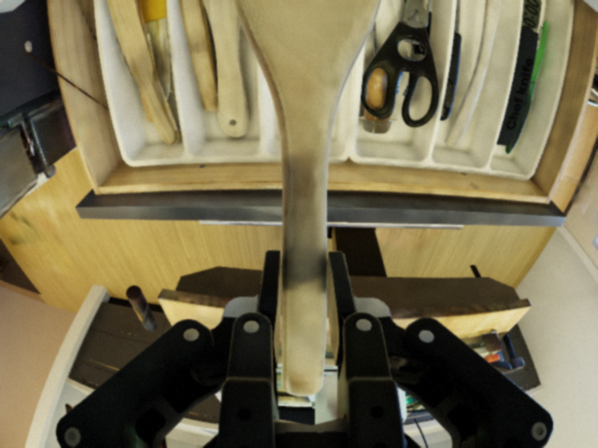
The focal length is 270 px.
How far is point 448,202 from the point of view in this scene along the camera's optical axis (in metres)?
0.262

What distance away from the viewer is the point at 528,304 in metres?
0.337

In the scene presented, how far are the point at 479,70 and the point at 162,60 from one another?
0.362m

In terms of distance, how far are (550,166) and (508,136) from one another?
76 millimetres

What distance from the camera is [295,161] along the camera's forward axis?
0.098 m

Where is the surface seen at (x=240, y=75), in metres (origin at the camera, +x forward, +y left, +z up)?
(0.256, 0.063, 0.160)

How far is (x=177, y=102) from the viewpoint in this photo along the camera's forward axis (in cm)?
25.0

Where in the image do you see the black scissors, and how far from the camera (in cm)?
[413, 35], 21.0 cm

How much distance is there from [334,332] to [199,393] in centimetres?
5.2

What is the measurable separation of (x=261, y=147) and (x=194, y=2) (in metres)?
0.180

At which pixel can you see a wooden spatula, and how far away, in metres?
[306,92], 0.088 metres

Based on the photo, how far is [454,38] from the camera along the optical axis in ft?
0.700

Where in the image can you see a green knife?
(523, 116)

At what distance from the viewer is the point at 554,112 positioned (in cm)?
22.0

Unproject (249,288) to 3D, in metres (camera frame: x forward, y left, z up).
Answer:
(0.377, 0.072, -0.094)

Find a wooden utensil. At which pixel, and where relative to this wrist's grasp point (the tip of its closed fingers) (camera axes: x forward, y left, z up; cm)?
[121, 13], offset (6.3, 19.6, 24.8)

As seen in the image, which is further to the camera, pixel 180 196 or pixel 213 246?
pixel 213 246

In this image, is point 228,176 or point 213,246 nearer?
point 228,176

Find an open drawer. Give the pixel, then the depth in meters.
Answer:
(433, 193), 0.270 meters

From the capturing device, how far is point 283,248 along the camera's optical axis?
0.115m

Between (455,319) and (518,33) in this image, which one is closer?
(518,33)

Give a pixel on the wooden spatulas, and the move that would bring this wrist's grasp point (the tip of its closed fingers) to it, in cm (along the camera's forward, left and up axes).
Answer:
(223, 21), offset (8.7, 7.7, 22.0)

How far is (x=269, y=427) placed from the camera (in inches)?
1.77
